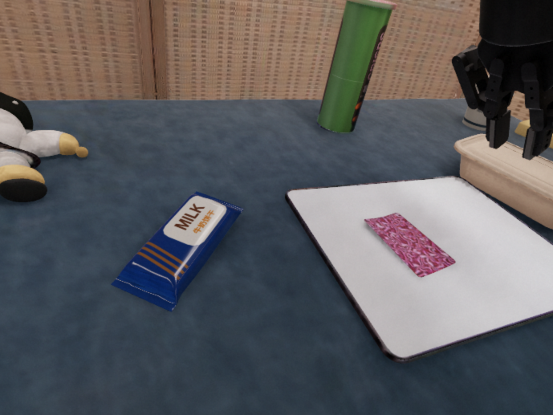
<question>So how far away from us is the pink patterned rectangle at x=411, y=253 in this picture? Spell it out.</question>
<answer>thirty-five centimetres</answer>
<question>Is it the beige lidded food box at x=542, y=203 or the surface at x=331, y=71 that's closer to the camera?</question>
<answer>the beige lidded food box at x=542, y=203</answer>
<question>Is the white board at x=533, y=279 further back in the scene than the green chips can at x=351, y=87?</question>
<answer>no</answer>
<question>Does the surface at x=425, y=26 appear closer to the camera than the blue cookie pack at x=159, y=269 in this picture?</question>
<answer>no</answer>
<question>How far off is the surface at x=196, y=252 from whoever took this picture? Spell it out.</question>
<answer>twenty-nine centimetres</answer>
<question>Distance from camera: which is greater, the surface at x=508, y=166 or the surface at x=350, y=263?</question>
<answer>the surface at x=508, y=166</answer>
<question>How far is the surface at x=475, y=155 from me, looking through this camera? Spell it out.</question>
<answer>forty-nine centimetres</answer>
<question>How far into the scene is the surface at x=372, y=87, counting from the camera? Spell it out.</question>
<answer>one hundred one centimetres</answer>
